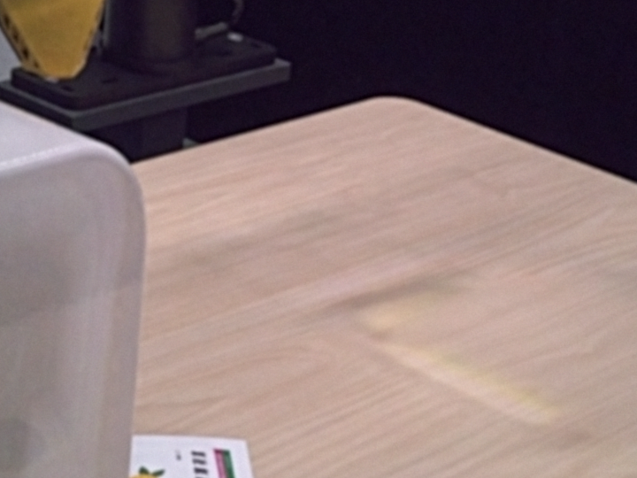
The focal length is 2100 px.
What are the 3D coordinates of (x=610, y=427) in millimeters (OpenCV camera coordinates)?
(146, 94, 1053)

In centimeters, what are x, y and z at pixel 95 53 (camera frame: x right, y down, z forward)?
(-15.5, -12.8, 145.0)

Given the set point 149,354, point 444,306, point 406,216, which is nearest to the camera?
point 149,354

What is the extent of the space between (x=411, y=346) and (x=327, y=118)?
356 millimetres

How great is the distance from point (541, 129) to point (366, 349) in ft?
4.590

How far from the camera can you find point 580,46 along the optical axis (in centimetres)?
237.7

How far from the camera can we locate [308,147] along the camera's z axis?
1.383m

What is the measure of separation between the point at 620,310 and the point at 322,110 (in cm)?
154.8

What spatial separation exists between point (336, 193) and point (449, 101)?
1284mm

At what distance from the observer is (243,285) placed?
1167 mm

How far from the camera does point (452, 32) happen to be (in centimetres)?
255.3

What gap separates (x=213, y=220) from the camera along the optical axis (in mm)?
1249

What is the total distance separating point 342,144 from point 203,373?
0.365 meters

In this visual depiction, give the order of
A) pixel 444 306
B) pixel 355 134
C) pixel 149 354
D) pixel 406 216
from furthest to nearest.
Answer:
pixel 355 134 > pixel 406 216 > pixel 444 306 > pixel 149 354

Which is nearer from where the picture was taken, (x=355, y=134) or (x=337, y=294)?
(x=337, y=294)

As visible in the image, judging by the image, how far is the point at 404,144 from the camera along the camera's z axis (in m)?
1.407

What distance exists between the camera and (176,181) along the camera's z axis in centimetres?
130.2

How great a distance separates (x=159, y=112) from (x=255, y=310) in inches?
13.40

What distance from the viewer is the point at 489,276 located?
1.214 metres

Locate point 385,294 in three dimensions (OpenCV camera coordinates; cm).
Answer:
(3.7, 3.1, 117.5)

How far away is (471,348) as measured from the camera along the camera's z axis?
1122 millimetres

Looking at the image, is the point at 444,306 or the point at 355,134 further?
the point at 355,134
